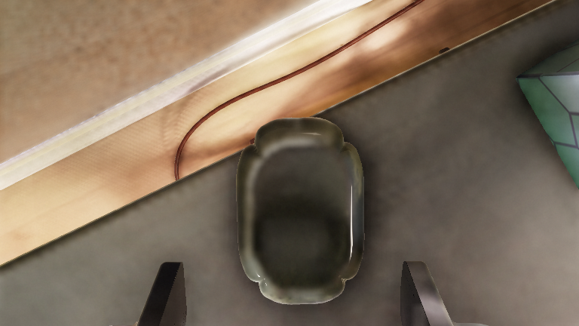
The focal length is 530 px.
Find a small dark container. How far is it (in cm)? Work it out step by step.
Position in the image: (303, 234)
Edges: (299, 117), (301, 303)
Size in the image = √((301 − 299)² + (303 − 117)²) = 186 px
Actual size ≈ 6.7 cm
Distance = focal length × actual size / size in the image = 530 × 6.7 / 186 = 19.1 cm
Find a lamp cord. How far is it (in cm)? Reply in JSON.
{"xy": [234, 99], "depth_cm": 84.9}
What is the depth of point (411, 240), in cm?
20.7
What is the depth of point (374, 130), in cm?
20.2
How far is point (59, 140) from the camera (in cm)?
78.5
